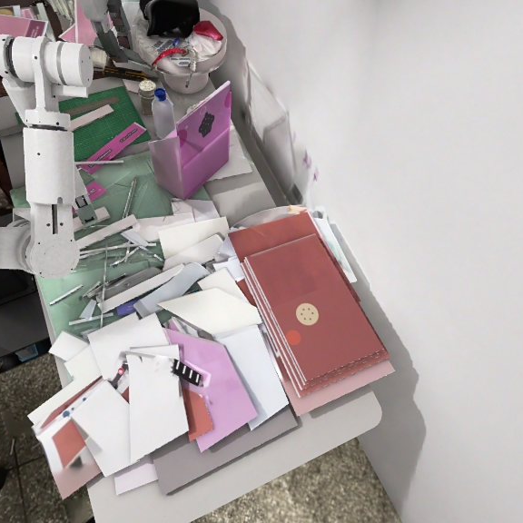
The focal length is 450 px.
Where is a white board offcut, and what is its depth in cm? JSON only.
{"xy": [229, 316], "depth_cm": 102.6}
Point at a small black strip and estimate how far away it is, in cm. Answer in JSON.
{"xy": [185, 374], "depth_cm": 93.8}
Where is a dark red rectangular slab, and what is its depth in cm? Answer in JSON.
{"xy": [320, 330], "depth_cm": 101.8}
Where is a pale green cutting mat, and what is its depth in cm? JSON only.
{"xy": [148, 203], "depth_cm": 118.7}
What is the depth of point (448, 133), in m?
0.73
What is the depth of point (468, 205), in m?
0.74
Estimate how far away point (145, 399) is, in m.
0.91
